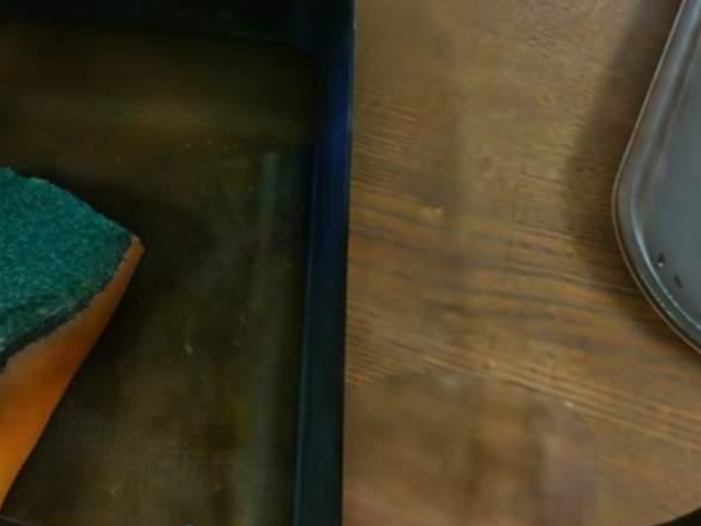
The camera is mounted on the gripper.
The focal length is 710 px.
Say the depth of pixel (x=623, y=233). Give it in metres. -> 0.210 metres
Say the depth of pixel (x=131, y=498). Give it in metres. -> 0.172 metres
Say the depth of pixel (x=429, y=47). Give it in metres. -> 0.258 metres
